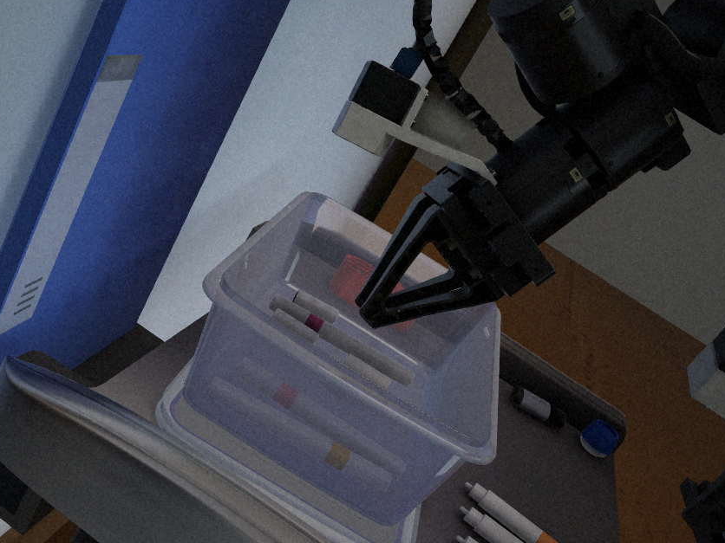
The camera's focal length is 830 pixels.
Query: What's the distance between the blue cap near (602, 434) and pixel (483, 125)?
[A] 396 millimetres
[B] 702 millimetres
Result: [A]
Query: Where along the depth axis is pixel (663, 65), counting from the camera?
[A] 2196 millimetres
[B] 456 millimetres
[C] 1001 millimetres
Result: [B]
Query: How do pixel (569, 150) and the white marker near (504, 539) compare, which is closer to the camera?
[A] the white marker near (504, 539)
[B] pixel (569, 150)
Result: [B]
Query: From the camera, how far is the blue cap near (602, 434)?
[A] 413 millimetres
[B] 751 millimetres
Result: [B]
Query: What is the distance between pixel (713, 48) and the white marker near (504, 539), measured point to point?
[A] 1182 millimetres
[B] 2261 millimetres
[C] 323 millimetres
[D] 618 millimetres
Result: [C]
Query: Estimate how far pixel (569, 150) lies from pixel (619, 87) in the physical scene.
[A] 29 millimetres
[B] 42 millimetres
Result: [B]
